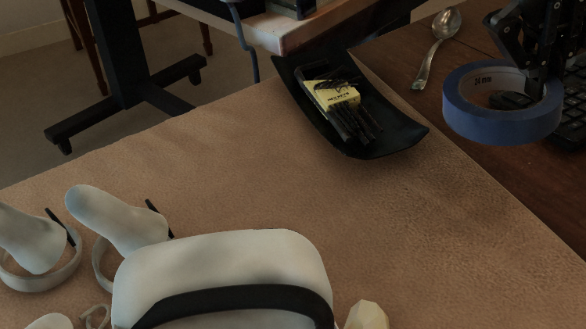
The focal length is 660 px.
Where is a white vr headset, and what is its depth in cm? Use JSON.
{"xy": [282, 275], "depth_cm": 49.9}
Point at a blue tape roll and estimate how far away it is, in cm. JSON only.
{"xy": [501, 125], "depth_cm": 58.0}
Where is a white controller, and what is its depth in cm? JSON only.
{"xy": [113, 229], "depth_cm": 57.1}
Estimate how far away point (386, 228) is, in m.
0.66
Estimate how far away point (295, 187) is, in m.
0.72
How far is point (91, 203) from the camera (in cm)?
55.1
